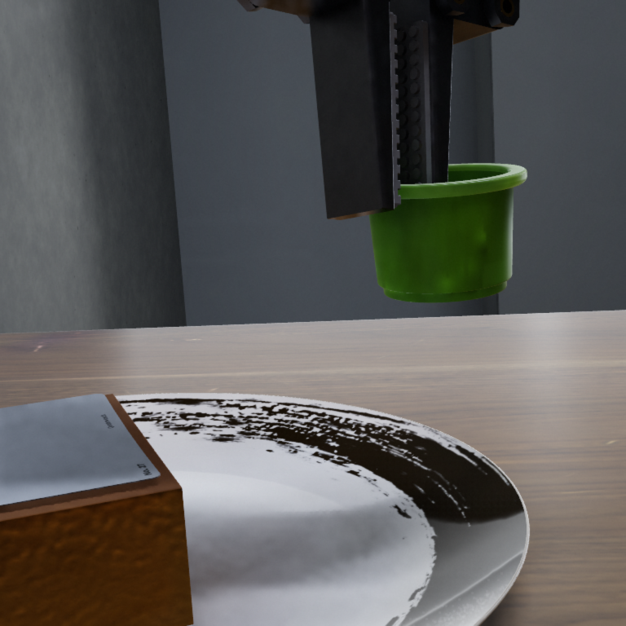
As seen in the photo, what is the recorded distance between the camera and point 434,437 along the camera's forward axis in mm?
384

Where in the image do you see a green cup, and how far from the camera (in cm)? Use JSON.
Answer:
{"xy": [445, 253], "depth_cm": 31.9}

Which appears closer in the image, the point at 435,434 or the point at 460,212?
the point at 460,212

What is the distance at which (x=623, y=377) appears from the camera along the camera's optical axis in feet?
1.655

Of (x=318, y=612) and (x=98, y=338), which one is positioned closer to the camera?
(x=318, y=612)

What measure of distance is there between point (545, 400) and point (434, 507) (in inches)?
5.81

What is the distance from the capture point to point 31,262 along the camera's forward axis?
6.934 ft

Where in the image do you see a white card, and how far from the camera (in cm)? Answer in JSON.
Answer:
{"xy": [94, 456], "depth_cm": 30.8}

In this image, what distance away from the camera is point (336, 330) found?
629 mm

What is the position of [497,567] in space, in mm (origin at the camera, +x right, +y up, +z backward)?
(46, -64, -288)

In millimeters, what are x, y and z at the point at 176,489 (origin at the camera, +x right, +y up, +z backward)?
(-34, -43, -283)

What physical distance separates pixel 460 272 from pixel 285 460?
0.382 feet

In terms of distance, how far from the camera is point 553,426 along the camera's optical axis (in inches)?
17.49

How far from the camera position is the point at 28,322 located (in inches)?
82.16

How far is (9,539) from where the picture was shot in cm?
27.1

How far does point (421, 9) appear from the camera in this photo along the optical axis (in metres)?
0.324

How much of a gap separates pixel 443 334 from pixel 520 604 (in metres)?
0.309

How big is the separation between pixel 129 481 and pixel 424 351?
30.5 centimetres
